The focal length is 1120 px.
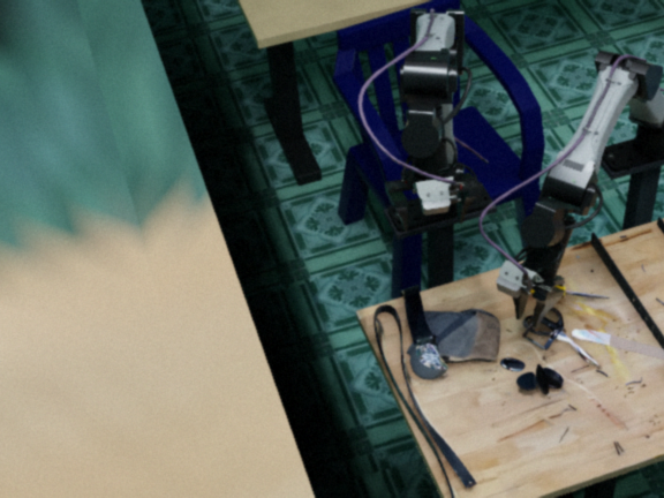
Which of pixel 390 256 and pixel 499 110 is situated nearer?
pixel 390 256

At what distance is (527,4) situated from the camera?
12.082ft

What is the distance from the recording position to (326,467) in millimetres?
2489

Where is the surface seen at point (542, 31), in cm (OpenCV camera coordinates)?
(66.7, -68.9, 356.9)

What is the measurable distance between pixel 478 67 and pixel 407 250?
3.275ft

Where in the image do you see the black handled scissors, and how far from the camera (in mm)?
(561,337), 1994 mm

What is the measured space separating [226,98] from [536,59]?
96.3cm

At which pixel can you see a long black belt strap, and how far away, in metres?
(451, 457), 1.833 metres

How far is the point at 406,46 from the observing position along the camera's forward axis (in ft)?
9.119

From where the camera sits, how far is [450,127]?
6.673 feet

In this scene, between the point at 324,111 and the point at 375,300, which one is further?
the point at 324,111

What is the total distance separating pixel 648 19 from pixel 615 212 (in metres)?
0.907

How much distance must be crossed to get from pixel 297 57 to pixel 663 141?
5.168 feet

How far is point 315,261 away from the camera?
293.6 cm

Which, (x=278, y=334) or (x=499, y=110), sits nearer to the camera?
(x=278, y=334)

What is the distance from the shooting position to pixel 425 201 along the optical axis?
5.499 feet

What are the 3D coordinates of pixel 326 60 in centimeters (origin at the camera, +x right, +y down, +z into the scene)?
(-1.6, -59.5, 354.8)

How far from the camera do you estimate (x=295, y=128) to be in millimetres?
3202

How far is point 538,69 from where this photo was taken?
343.3 centimetres
